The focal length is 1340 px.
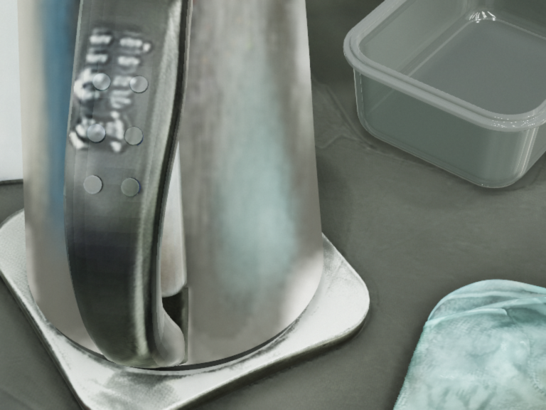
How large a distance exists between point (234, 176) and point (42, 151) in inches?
3.49

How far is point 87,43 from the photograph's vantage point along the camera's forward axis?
19.94 inches

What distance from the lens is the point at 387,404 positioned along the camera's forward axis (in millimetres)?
661

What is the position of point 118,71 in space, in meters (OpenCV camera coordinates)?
(-0.058, -0.050, 0.500)

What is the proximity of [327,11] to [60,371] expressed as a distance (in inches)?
14.09

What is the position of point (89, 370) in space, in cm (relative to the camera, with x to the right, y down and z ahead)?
(-9.0, 8.1, 65.8)

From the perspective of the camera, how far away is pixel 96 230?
0.500 metres

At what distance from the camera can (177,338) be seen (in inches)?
23.88

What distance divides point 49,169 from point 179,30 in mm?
124

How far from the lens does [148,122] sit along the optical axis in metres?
0.496

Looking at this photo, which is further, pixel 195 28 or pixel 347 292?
pixel 347 292

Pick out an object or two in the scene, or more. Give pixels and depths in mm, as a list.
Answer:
- silver electric kettle (198, 277): 616 mm

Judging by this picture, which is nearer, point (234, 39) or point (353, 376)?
point (234, 39)

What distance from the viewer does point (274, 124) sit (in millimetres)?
590

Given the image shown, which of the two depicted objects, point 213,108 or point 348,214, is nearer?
point 213,108

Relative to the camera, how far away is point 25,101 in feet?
1.979

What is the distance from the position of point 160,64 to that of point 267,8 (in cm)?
7.2

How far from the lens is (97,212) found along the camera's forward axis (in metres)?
0.498
